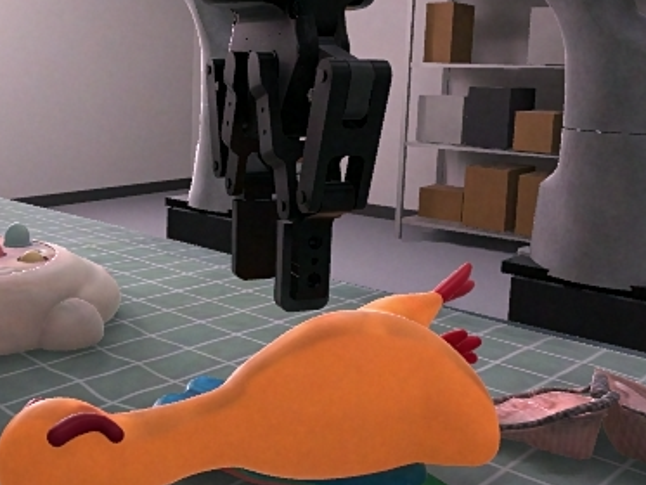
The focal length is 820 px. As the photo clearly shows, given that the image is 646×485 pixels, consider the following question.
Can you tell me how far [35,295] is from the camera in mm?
546

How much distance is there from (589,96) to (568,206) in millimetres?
106

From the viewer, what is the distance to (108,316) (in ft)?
1.981

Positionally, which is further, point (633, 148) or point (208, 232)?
point (208, 232)

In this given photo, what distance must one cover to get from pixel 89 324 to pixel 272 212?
0.756ft

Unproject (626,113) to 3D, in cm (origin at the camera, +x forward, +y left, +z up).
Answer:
(77.6, -26.9, 11.7)

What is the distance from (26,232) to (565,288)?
1.625 ft

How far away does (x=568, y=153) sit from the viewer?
82.0cm

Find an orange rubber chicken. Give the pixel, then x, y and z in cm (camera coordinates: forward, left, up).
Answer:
(381,414), at (35.5, -2.3, -7.1)

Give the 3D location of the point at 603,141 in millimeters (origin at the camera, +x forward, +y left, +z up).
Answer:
(789, -253, 94)

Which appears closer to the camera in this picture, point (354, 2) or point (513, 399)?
point (354, 2)

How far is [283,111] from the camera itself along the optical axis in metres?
0.327

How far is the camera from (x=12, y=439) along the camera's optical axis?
29.6cm

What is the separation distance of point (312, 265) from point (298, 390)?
2.08 inches

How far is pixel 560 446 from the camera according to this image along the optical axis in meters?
0.450

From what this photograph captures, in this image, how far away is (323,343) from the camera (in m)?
0.361

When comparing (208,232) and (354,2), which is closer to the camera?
(354,2)

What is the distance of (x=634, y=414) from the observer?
17.22 inches
